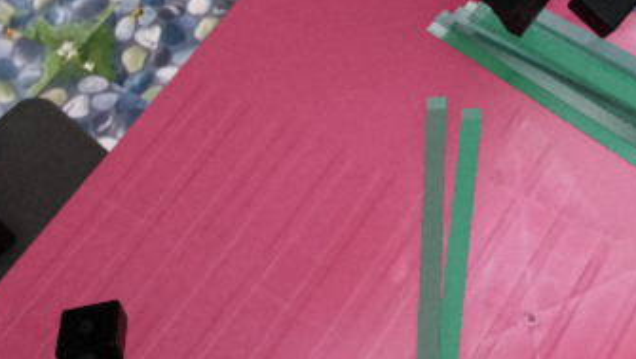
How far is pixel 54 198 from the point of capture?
53.53 inches

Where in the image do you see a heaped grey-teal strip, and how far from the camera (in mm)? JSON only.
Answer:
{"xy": [627, 57], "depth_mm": 934}

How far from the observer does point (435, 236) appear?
34.91 inches

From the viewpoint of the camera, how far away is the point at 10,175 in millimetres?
1390

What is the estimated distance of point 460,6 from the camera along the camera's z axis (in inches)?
39.04

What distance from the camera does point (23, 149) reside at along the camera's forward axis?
4.616ft

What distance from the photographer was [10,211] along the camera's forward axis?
136.2cm

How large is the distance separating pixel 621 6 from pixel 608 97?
4.58 inches

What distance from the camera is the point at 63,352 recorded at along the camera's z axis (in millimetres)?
725

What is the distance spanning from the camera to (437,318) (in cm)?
85.0

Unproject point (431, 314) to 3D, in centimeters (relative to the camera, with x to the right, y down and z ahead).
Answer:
(9.3, 10.9, 85.3)

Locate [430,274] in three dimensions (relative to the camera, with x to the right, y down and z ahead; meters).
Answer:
(0.094, 0.078, 0.871)
